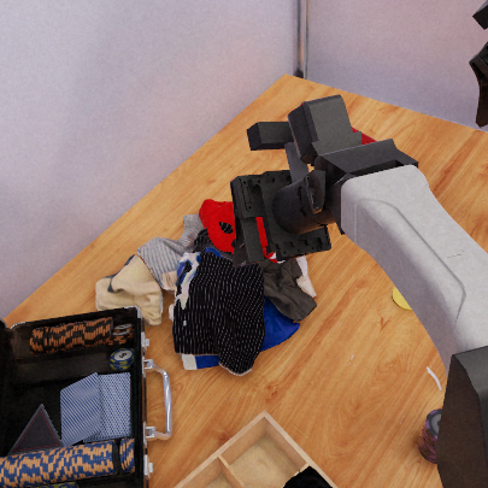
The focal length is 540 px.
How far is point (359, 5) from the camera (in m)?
1.148
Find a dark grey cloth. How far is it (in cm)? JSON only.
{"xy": [294, 307], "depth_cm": 79.4}
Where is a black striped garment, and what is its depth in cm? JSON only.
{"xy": [227, 329], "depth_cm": 77.3}
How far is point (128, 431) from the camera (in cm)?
71.0
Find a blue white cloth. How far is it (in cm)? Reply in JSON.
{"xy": [275, 333], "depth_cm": 80.0}
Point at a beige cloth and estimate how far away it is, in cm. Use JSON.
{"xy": [140, 289], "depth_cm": 85.9}
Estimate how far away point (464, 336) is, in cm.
30.4
